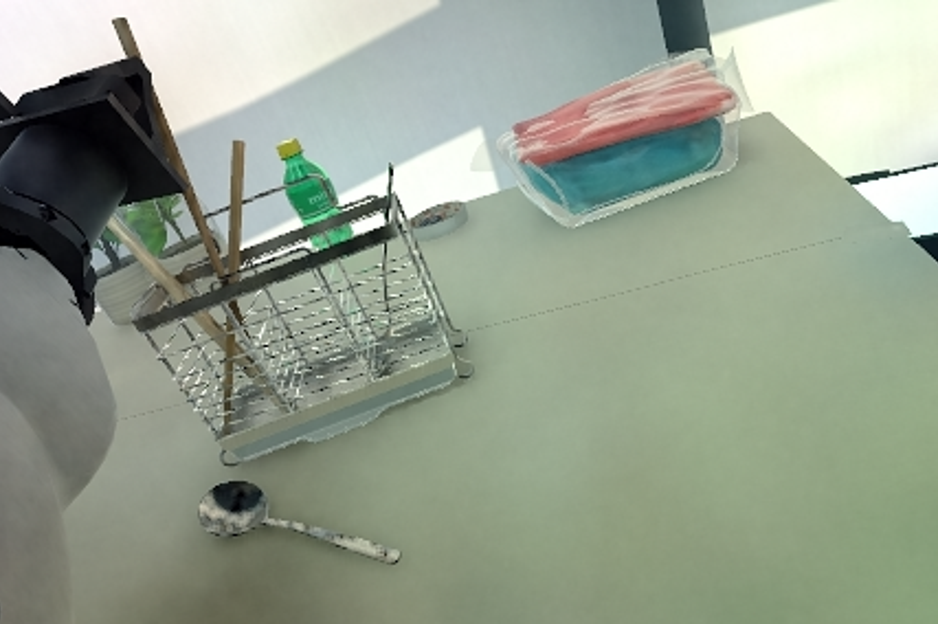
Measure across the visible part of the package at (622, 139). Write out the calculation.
Real size ≈ 25.8 cm
Opposite edges: (516, 178), (746, 94)
Size in the image = √((746 - 516)² + (178 - 94)²) = 245 px
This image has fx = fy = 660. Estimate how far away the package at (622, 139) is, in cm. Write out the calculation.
Distance = focal length × real size / size in the image = 660 × 25.8 / 245 = 69.5 cm
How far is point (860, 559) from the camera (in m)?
0.296
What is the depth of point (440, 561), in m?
0.377
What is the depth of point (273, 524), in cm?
44.6
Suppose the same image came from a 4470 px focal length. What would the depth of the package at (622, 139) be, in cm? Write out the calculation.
Distance = focal length × real size / size in the image = 4470 × 25.8 / 245 = 470.7 cm
